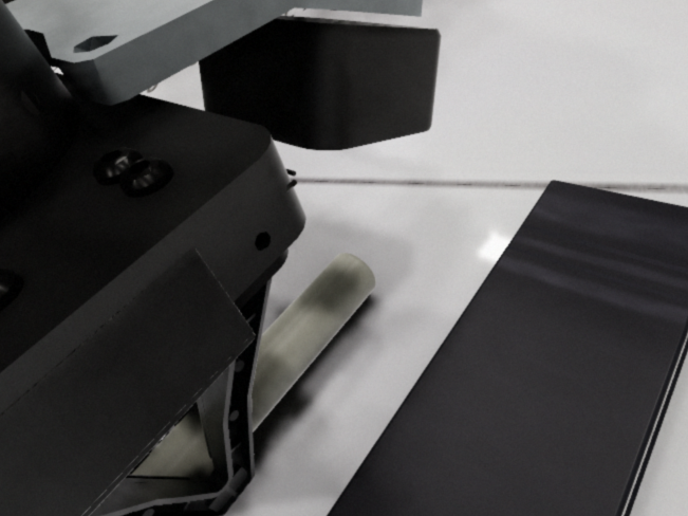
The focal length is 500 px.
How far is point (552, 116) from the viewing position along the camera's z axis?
8.44 inches

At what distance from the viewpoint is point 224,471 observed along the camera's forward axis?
130mm

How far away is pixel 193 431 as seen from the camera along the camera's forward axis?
13.5cm

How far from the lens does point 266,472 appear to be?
141mm

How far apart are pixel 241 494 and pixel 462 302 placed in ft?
0.278

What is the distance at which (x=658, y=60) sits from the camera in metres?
0.220

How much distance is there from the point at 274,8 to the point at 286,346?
93 mm

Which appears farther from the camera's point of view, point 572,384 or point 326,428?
point 326,428

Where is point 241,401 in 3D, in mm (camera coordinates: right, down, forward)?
(-24, 35, 124)

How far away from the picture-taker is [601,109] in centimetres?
20.7

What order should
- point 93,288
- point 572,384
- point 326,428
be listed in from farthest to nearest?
1. point 326,428
2. point 572,384
3. point 93,288

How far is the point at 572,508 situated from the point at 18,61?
100mm

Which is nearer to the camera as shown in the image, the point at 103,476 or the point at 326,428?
the point at 103,476

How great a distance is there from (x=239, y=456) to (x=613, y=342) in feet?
0.324

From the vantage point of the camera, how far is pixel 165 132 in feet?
0.228

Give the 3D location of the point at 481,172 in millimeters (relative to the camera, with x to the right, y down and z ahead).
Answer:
(58, -35, 202)

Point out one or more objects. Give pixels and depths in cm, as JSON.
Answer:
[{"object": "black whiteboard eraser", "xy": [583, 386], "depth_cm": 8.8}]

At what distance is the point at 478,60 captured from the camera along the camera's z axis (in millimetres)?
269
